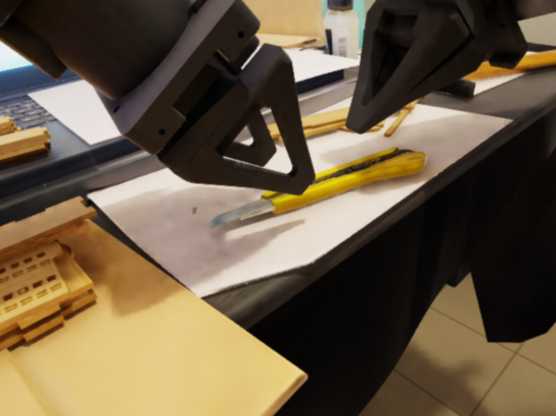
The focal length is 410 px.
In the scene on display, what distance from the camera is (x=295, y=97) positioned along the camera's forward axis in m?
0.18

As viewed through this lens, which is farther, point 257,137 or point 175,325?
point 257,137

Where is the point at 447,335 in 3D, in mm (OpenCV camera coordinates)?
(470, 355, 1141)

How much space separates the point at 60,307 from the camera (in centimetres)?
18.4

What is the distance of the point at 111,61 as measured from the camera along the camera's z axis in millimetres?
155

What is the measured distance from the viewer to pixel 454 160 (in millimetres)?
289

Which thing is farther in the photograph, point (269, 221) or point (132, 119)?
point (269, 221)

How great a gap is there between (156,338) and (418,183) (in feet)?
0.60

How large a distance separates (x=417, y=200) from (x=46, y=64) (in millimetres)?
215

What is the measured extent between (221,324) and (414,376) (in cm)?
101.5

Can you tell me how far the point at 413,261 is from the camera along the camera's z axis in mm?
287

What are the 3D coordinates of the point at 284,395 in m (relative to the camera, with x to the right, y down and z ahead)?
(0.002, 0.066, 0.144)

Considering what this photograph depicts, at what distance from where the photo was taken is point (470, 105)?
1.273 ft

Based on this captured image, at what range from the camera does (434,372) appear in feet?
3.43

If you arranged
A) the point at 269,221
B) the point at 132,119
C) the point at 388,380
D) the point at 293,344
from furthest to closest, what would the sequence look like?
the point at 388,380
the point at 269,221
the point at 293,344
the point at 132,119

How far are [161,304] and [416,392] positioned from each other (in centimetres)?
99.1

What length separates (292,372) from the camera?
15.2cm
